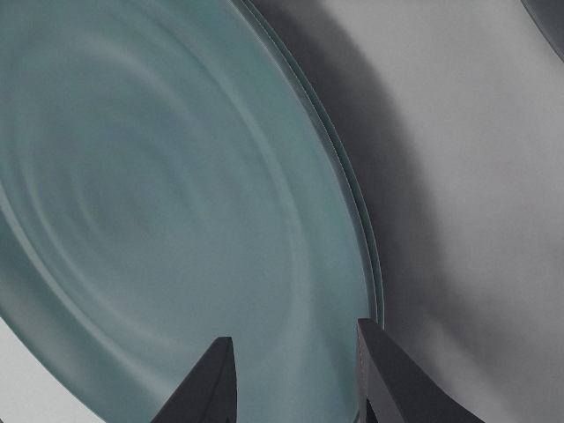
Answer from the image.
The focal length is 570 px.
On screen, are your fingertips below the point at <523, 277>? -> Yes.
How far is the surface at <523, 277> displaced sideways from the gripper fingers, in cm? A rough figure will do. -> 5cm right to line up with the surface at <523, 277>.
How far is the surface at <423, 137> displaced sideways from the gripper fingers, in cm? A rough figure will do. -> 3cm right to line up with the surface at <423, 137>.
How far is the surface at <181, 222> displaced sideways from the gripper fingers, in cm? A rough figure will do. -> 3cm left to line up with the surface at <181, 222>.
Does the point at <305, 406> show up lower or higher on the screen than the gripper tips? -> The point at <305, 406> is lower in the photo.
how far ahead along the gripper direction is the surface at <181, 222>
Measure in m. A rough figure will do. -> Around 0.05m to go.
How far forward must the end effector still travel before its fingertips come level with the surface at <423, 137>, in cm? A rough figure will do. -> The surface at <423, 137> is 3cm ahead.
